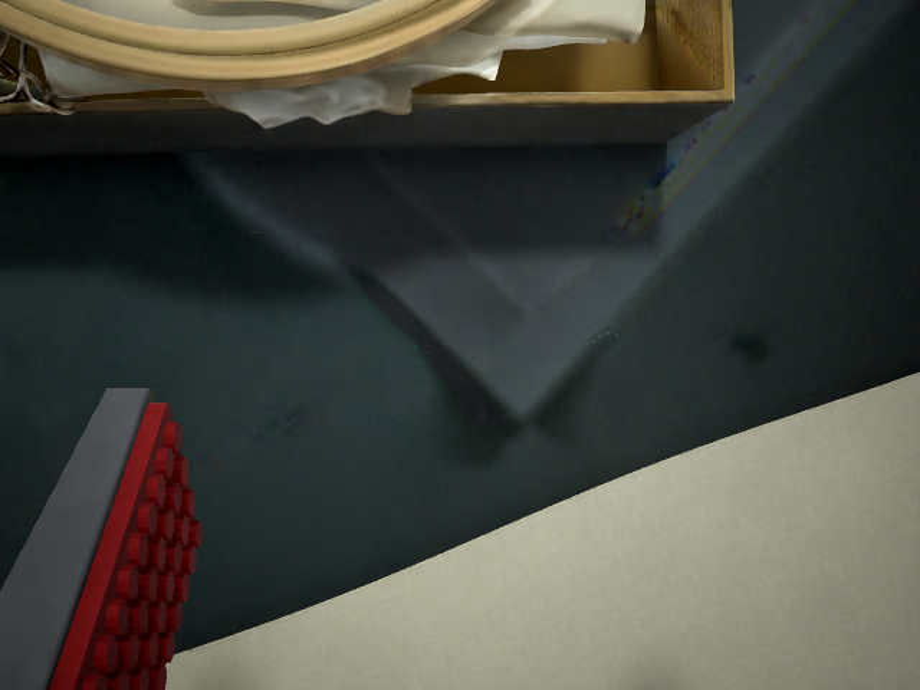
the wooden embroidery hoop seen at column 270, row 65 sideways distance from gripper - 4 cm left
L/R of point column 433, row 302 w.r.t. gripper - left
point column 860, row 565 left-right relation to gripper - right
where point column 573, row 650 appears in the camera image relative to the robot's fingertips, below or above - below
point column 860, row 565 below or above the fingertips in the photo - below
